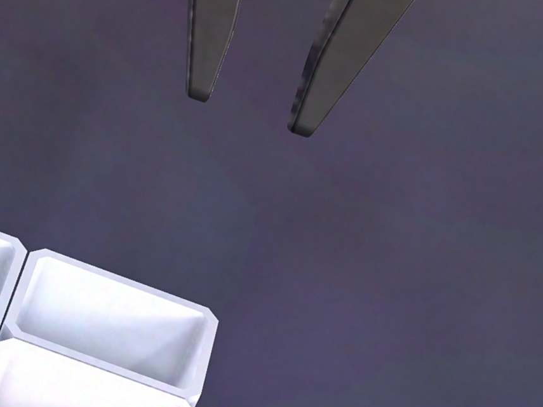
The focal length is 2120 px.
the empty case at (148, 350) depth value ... 39.2 cm
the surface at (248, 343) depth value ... 45.5 cm
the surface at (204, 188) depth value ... 48.9 cm
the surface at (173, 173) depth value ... 48.9 cm
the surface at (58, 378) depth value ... 36.5 cm
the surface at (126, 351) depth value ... 39.3 cm
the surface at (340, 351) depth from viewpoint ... 46.3 cm
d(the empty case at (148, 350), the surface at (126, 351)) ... 0.4 cm
